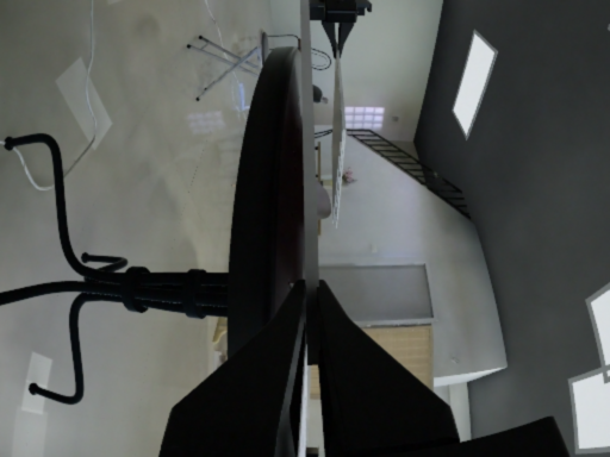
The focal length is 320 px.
### For this photo, is the point at x=293, y=409 or the folding chair near x=262, y=35 closer to the camera?
A) the point at x=293, y=409
B) the folding chair near x=262, y=35
A) the point at x=293, y=409

### The point at x=318, y=342 vs the point at x=259, y=360: is the first one nearer the camera?
A) No
B) Yes
A) No

### please estimate depth for the point at x=335, y=52
A) 73.8 centimeters
B) 45.7 centimeters
B) 45.7 centimeters

